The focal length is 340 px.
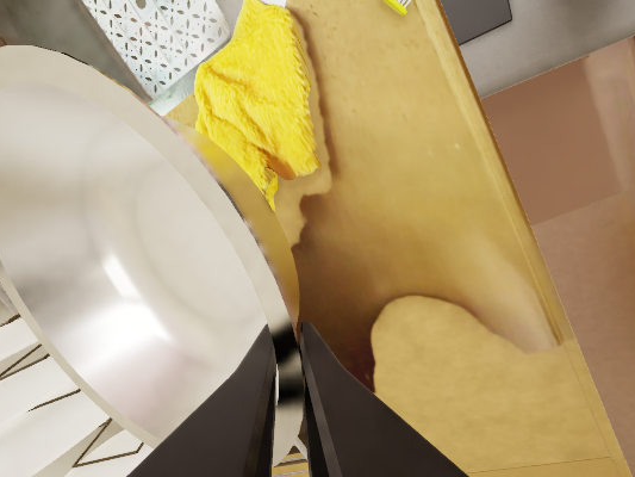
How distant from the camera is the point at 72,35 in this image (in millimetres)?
507

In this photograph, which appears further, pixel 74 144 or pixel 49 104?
pixel 74 144

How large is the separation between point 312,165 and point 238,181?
0.861 ft

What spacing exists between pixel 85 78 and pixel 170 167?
0.236 feet

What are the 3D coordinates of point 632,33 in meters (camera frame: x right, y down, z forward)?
(0.669, -0.437, 0.749)

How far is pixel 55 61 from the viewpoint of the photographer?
81 millimetres

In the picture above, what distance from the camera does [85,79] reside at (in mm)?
80

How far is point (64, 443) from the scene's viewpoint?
23.4 cm

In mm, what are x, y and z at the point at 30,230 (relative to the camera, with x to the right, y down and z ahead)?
(-141, -4, 157)

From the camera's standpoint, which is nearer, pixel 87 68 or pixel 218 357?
pixel 87 68

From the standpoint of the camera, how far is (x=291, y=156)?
0.36 meters

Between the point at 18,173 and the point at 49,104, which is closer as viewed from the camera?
the point at 49,104

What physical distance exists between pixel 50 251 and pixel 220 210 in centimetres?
14.5

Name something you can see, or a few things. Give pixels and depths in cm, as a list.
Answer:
- bowl (130,245): 18.4 cm

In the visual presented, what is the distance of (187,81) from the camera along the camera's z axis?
396mm

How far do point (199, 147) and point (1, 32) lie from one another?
0.55 metres

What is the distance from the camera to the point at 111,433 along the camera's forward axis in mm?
474

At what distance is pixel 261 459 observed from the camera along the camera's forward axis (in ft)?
0.28
